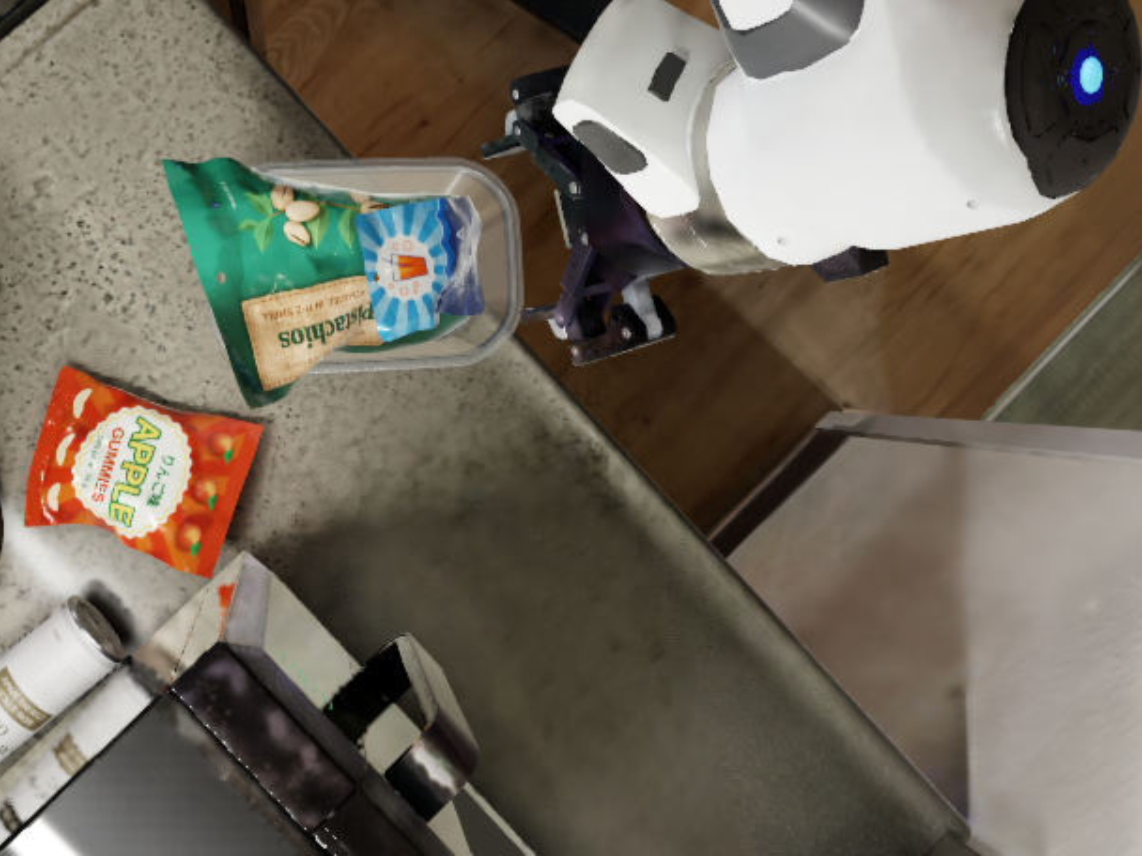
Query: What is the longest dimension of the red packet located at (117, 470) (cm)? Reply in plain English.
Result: close to 13.2 centimeters
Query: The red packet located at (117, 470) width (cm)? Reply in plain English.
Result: About 8.9 centimeters, judging by the image.
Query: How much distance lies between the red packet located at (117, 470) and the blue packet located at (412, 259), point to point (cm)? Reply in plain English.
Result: Looks like 23.0 centimeters.
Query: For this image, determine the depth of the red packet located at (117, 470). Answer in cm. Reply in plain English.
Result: Approximately 76.1 centimeters.
